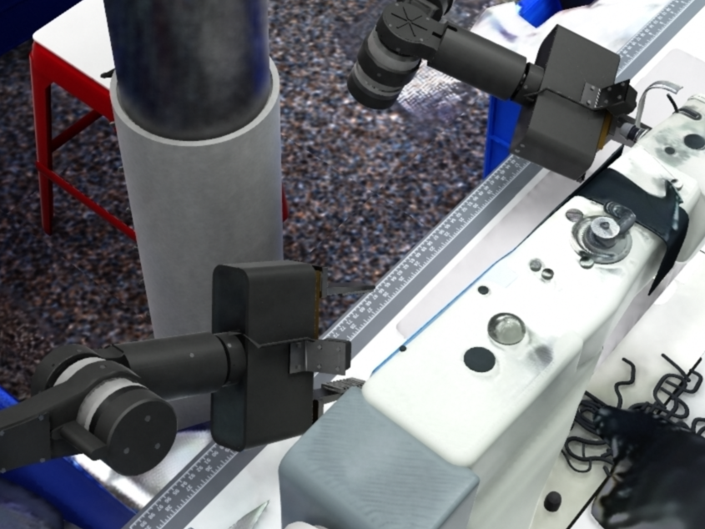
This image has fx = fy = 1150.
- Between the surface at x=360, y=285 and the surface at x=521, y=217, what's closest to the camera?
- The surface at x=360, y=285, it seems.
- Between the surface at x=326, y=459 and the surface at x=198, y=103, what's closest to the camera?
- The surface at x=326, y=459, it seems.
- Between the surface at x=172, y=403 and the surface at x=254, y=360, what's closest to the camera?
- The surface at x=254, y=360, it seems.
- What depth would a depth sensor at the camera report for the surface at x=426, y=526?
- Depth: 74.3cm.
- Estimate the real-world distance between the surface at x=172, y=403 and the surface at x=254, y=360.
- 75.7cm or so.
